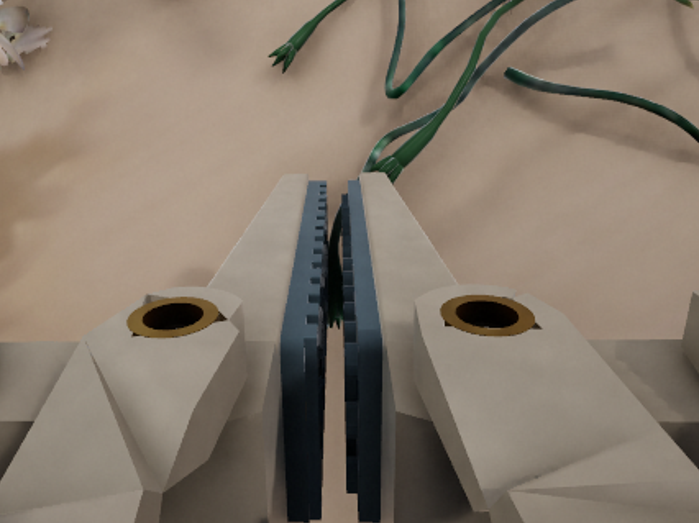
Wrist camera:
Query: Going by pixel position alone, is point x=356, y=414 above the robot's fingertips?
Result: no
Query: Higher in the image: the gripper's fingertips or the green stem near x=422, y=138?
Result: the green stem near x=422, y=138
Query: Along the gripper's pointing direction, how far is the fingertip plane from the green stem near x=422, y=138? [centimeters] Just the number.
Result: 1.3
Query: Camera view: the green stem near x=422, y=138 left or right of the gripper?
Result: right
